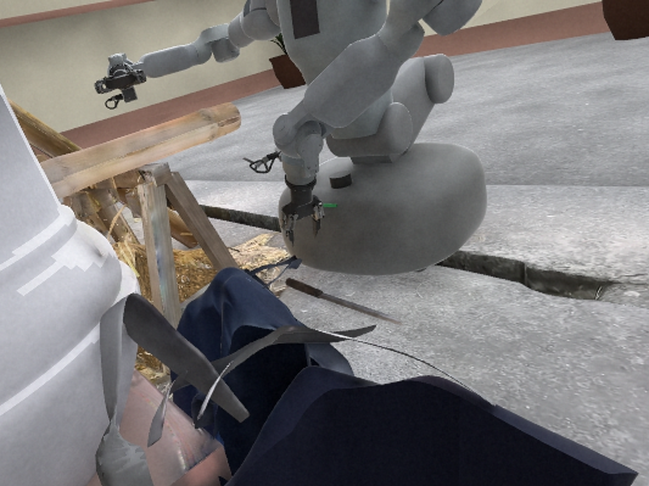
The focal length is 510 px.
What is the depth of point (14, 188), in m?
0.461
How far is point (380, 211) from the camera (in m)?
1.238
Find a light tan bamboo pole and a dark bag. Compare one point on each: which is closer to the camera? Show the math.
Light tan bamboo pole: pixel (147, 140), depth ≈ 117.6 cm
Dark bag: pixel (425, 430), depth ≈ 53.0 cm
Depths: 53.0 < 117.6
Closer to the camera: dark bag
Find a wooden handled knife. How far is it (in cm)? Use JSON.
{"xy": [308, 288], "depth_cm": 140.3}
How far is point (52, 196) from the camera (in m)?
0.537
